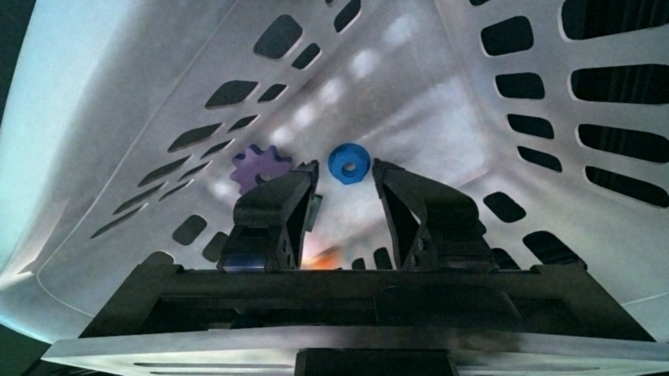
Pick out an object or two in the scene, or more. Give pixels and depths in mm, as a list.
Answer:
- blue round toy (348, 151): 147 mm

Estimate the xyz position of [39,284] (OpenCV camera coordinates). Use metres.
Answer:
(-0.133, 0.043, 0.088)

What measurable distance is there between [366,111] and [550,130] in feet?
0.468

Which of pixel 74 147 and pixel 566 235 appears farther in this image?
pixel 566 235

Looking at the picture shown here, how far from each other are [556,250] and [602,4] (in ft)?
0.694

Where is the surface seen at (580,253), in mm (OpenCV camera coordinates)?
(129, 34, 102)

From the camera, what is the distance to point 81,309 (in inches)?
3.96

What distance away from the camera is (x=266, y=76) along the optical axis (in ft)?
0.254

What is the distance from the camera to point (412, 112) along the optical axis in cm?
13.9

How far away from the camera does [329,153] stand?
156mm

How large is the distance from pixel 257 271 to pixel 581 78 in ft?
0.736

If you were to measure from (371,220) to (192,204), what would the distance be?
0.160 meters

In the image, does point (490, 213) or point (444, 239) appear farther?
point (490, 213)

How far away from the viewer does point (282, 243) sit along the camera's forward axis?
76mm

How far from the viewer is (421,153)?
15.5 cm

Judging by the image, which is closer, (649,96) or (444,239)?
(444,239)

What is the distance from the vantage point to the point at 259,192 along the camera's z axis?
8.5 centimetres

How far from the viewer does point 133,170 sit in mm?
63
